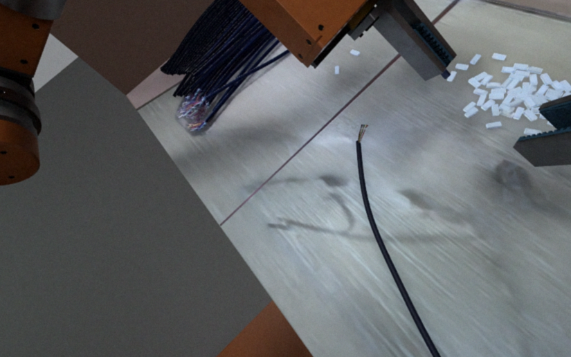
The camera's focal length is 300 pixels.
If I'm looking through this camera, how far away is pixel <227, 99>?
Options: 44.4 cm | 28.5 cm
Answer:
44.4 cm
The black cable @ <366, 201> to pixel <298, 8>, how far?
Options: 9.9 cm | 17.9 cm
Answer:
17.9 cm
Give me the range from the camera to the black cable @ <366, 201>.
Options: 29.2 cm | 48.5 cm | 80.4 cm
Answer:
29.2 cm
